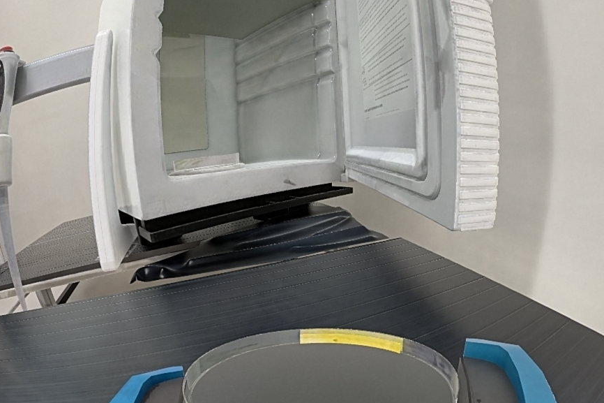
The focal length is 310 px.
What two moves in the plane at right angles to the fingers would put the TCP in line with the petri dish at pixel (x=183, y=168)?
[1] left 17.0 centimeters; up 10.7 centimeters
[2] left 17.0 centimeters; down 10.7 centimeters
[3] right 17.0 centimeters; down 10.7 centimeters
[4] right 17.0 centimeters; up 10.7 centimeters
1
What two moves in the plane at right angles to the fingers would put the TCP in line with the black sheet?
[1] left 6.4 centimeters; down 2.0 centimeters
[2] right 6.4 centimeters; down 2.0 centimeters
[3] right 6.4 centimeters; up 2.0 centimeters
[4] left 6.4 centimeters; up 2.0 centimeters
4
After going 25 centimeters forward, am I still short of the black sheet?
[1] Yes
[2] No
2
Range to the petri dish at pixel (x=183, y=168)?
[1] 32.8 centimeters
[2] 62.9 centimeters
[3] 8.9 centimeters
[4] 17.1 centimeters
1
